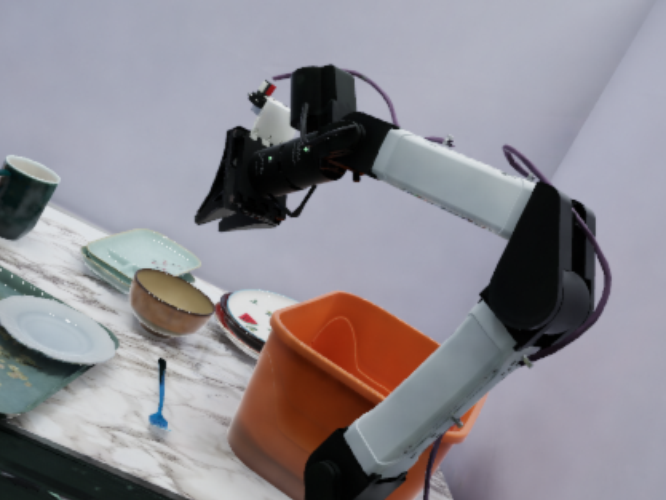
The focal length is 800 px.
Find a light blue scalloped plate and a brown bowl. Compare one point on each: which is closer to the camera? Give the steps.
Light blue scalloped plate: pixel (85, 336), depth ~ 102.3 cm
Brown bowl: pixel (168, 296), depth ~ 125.4 cm
Depths: 102.3 < 125.4
Answer: light blue scalloped plate
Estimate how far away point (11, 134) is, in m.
1.455
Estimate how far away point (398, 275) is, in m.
1.571
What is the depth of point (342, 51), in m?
1.469
